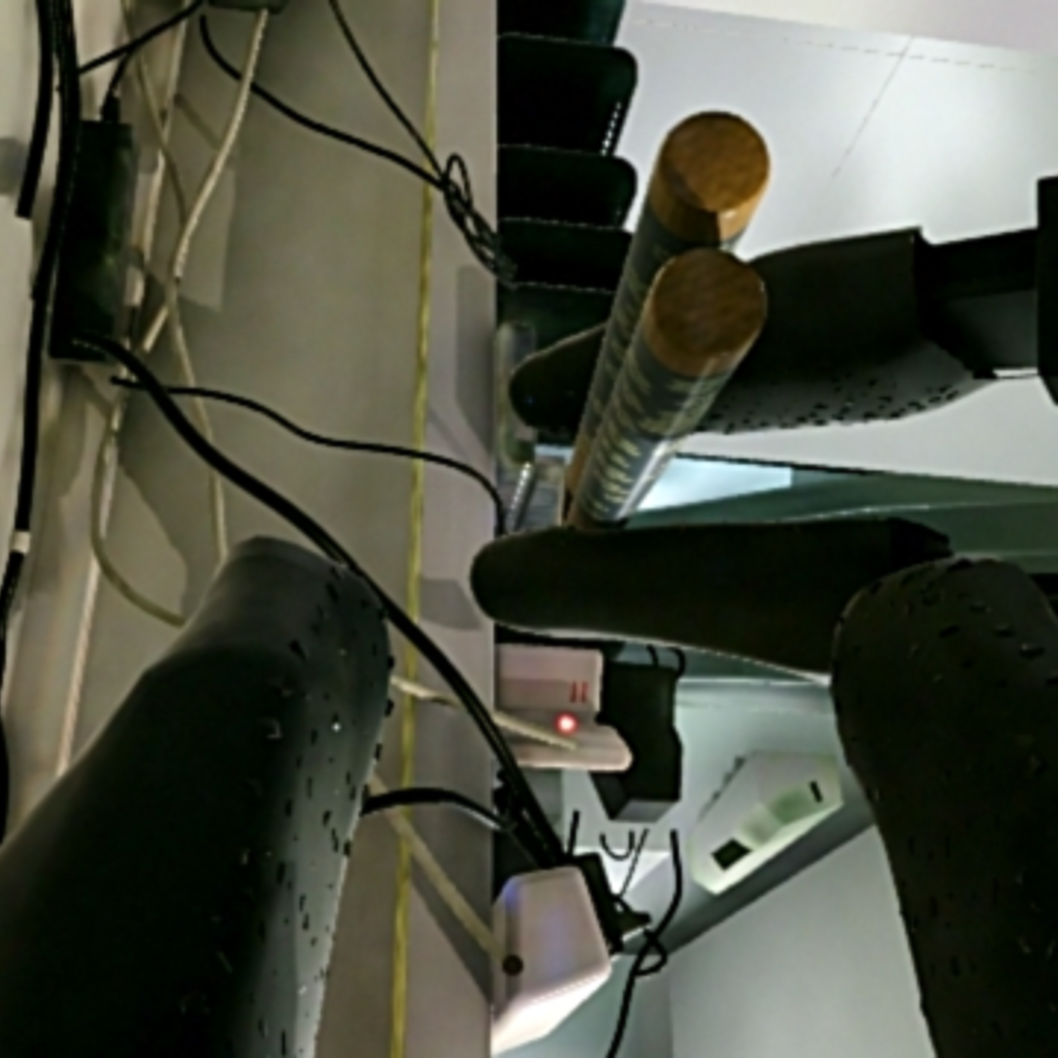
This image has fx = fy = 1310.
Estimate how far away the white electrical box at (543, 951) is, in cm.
57.9
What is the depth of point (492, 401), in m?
0.760
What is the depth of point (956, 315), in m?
0.144
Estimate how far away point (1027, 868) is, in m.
0.065
